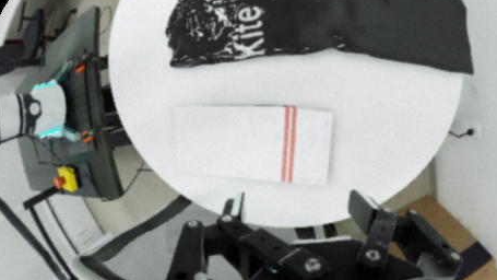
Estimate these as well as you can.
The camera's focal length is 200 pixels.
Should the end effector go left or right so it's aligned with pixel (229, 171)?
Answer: Looks like left.
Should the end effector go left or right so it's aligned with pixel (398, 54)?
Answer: Looks like right.
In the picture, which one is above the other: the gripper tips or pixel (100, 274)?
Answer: In the picture, the gripper tips are above pixel (100, 274).
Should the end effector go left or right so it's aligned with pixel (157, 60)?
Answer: Looks like left.
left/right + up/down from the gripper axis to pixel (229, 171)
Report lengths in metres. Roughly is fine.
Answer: You'd move 0.09 metres left and 0.06 metres down.
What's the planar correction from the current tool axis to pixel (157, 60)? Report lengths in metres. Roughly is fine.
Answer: Go 0.26 metres left and 0.19 metres up.
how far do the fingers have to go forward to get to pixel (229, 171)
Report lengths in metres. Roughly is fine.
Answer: 0.24 metres in the pointing direction.
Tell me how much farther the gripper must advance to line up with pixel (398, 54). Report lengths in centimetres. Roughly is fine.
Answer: About 18 centimetres, forward only.
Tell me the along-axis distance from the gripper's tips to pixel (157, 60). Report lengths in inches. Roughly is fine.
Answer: About 11 inches, forward only.
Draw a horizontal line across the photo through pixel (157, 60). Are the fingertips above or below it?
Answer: In the photo, the fingertips are below pixel (157, 60).
